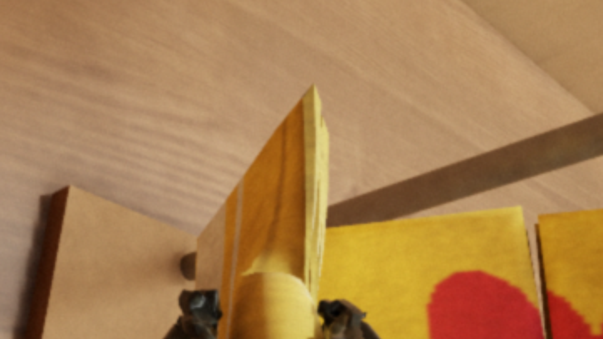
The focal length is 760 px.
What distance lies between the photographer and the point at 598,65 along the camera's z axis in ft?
2.768

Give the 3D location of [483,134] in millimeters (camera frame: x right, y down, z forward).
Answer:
(155, -31, 657)

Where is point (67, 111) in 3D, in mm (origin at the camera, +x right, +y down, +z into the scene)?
(-100, -25, 318)

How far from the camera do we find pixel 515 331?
15.0cm

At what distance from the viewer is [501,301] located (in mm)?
154

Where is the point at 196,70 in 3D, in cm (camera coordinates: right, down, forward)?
(-5.5, -5.2, 39.1)

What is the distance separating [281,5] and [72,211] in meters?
0.231

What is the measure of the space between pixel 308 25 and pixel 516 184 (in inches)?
11.23

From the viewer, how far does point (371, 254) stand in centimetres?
16.6

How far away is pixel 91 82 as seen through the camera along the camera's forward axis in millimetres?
333

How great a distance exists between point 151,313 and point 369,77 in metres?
0.280

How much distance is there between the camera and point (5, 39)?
304 mm

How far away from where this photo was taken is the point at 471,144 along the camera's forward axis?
63.2cm

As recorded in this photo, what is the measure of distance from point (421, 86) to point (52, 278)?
382 mm

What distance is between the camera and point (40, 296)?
0.277 metres

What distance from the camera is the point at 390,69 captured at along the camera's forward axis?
0.561 m
